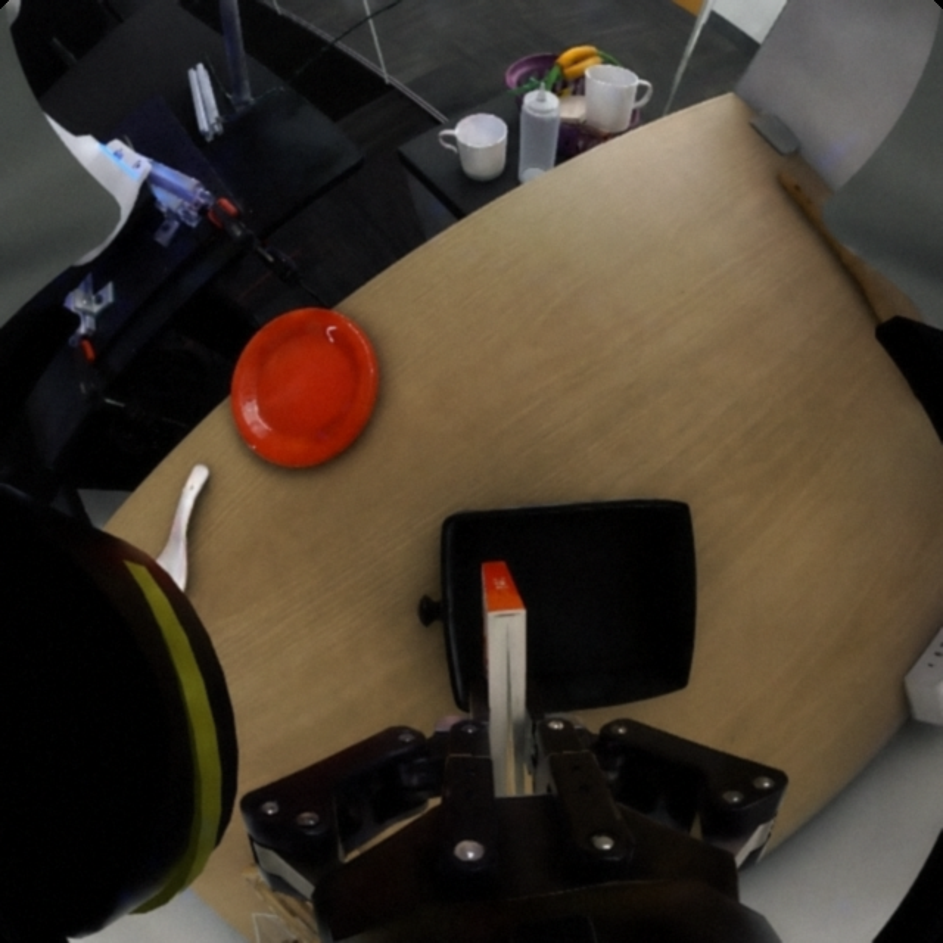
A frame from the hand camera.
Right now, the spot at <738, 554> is 27.3 centimetres from the gripper tips.
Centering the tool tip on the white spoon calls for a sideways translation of 28.2 centimetres to the left.
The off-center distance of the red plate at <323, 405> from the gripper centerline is 13.3 centimetres to the left.
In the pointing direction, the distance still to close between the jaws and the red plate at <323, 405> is 18.5 centimetres.
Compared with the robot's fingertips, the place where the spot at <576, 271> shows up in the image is higher.
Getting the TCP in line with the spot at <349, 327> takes 11.1 centimetres to the left and 21.4 centimetres up.
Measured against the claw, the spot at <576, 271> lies right.
